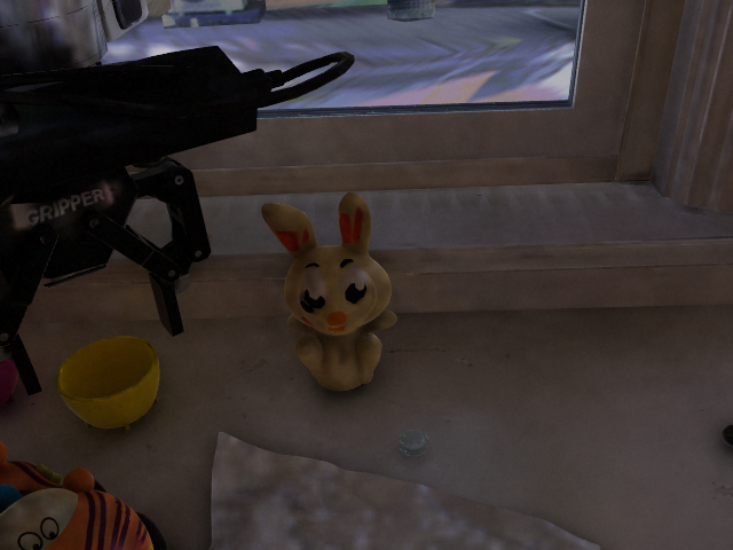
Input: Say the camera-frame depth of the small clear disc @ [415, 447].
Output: 38.4 centimeters
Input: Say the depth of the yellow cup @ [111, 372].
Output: 44.4 centimeters
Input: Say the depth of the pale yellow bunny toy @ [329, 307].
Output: 38.0 centimeters
